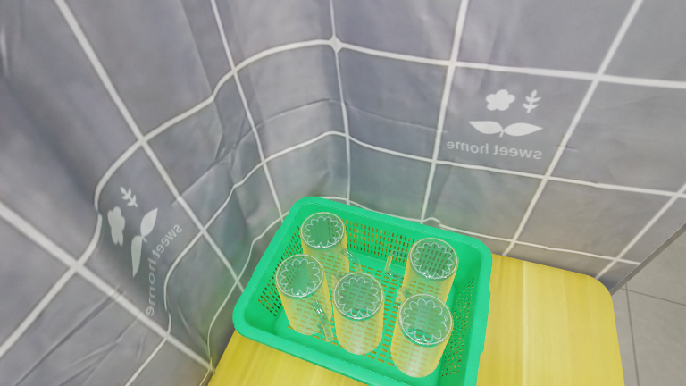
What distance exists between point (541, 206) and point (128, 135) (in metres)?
0.56

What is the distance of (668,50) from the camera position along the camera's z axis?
37.2cm

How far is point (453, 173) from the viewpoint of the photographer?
584 millimetres

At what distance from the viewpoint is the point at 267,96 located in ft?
1.75

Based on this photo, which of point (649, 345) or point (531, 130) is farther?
point (649, 345)

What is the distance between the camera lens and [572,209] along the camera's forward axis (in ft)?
1.85

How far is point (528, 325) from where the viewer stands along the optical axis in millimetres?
617

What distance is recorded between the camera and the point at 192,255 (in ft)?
1.67

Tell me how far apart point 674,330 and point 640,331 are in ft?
0.38

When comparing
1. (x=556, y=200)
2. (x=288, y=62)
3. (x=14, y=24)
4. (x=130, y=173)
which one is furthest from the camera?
(x=556, y=200)

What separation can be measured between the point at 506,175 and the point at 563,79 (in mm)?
163

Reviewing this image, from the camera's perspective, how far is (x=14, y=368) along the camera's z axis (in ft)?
0.89

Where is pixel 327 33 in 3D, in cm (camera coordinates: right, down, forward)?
(-2.0, -20.6, 48.7)

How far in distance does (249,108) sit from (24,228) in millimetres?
312

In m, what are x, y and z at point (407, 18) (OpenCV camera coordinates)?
(0.074, -0.201, 0.432)

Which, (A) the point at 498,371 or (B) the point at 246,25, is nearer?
(B) the point at 246,25

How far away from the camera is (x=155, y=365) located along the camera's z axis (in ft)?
1.38
